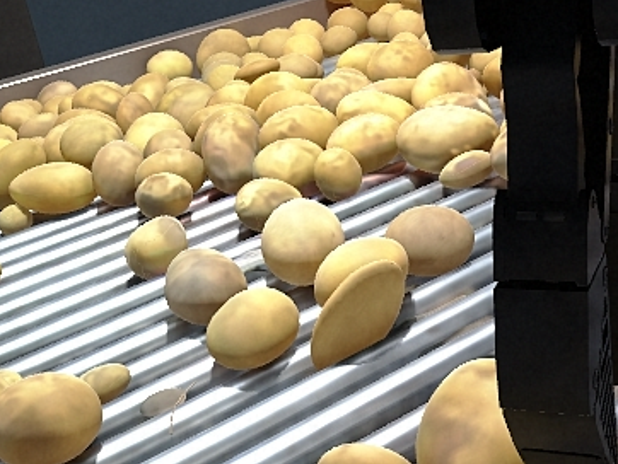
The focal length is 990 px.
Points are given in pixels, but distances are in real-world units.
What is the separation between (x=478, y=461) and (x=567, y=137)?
13.2 cm

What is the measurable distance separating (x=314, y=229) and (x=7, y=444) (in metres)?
0.204

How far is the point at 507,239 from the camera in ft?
0.819

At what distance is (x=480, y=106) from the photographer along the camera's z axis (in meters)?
0.745

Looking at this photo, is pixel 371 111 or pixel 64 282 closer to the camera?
pixel 64 282

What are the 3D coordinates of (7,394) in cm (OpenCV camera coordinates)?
(-13.1, 7.1, 43.5)

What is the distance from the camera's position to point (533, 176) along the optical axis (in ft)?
0.811

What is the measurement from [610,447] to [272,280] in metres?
0.327

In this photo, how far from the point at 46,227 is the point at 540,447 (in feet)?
1.836

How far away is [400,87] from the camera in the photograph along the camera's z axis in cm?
79.6

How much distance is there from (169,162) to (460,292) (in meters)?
0.291

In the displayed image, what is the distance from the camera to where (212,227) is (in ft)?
2.284

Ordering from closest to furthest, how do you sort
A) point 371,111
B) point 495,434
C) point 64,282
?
point 495,434 → point 64,282 → point 371,111

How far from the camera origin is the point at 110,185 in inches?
29.96

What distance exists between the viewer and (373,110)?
2.471ft

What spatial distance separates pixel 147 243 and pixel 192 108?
319 mm

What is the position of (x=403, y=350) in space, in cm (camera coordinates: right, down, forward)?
(4.6, 5.8, 47.9)

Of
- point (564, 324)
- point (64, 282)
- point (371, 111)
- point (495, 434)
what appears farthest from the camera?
point (371, 111)

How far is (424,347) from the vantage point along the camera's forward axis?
1.590 ft

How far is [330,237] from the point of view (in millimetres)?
551

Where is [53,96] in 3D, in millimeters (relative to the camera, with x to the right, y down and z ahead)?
(-262, -138, 1064)

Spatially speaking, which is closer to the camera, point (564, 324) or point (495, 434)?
point (564, 324)
